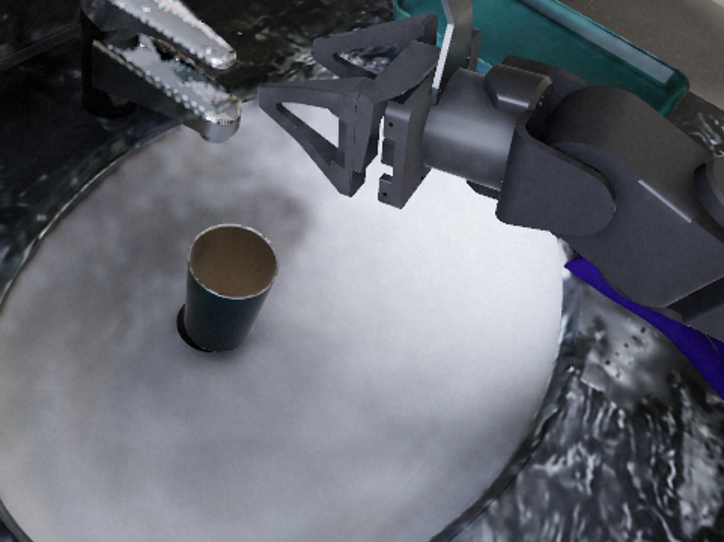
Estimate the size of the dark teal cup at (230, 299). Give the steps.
True size ≈ 11.4 cm
Edge pixels: (227, 350), (236, 224)
Size in pixels = √((236 − 227)² + (350 − 224)²) = 126 px
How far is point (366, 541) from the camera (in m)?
0.46
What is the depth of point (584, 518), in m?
0.40
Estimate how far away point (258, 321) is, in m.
0.65
